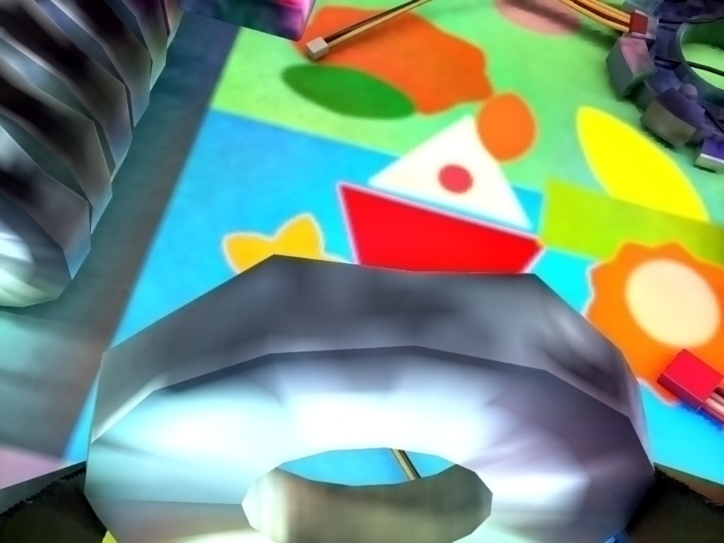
Between the point at (449,529) and the point at (595,419), the one that comes first in depth is the point at (595,419).
Between the point at (639,47) and the point at (124,506), the one that comes first in depth is the point at (124,506).
The depth of the point at (230,375) is 0.06 meters.
Relative to the camera, the point at (489,440) sits at a depth of 0.07 meters.
The point at (435,344) appears at a camera distance of 0.06 meters.
